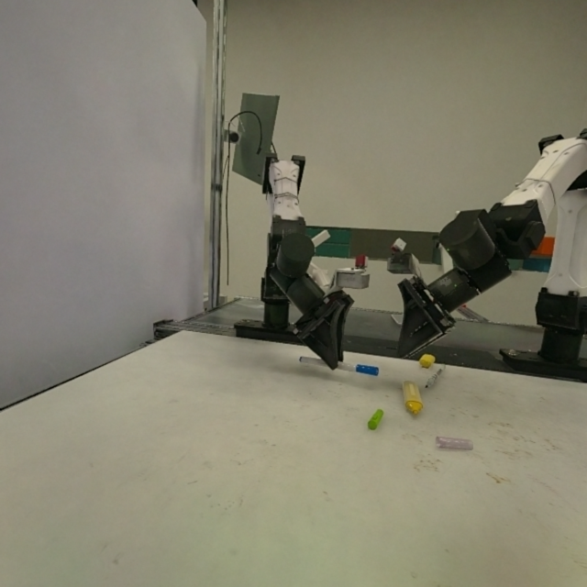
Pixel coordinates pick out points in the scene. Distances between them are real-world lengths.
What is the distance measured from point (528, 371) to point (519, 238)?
1.104 ft

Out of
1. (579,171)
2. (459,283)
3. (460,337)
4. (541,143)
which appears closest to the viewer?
(459,283)

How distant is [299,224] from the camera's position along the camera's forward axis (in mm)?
632

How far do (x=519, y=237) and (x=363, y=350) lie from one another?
0.380 metres

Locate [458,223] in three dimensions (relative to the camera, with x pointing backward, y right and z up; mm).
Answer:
(-469, 239, 102)

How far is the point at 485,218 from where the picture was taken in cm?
45.9

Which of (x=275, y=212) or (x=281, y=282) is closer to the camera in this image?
(x=281, y=282)

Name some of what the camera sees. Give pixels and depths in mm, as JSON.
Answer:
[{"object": "highlighter pen", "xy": [413, 404], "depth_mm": 469}, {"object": "pale purple pen cap", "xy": [439, 440], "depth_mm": 384}]

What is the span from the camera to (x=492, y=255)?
0.461m

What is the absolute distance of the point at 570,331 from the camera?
63.8 centimetres

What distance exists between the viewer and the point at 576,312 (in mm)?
605

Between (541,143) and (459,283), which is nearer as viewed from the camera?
(459,283)

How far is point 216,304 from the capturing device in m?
1.120

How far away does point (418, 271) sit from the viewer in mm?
559

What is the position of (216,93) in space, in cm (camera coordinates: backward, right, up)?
(-101.9, -24.2, 63.2)

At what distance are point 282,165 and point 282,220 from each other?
16.5cm

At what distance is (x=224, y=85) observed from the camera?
1.023 metres

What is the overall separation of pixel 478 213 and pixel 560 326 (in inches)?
14.77
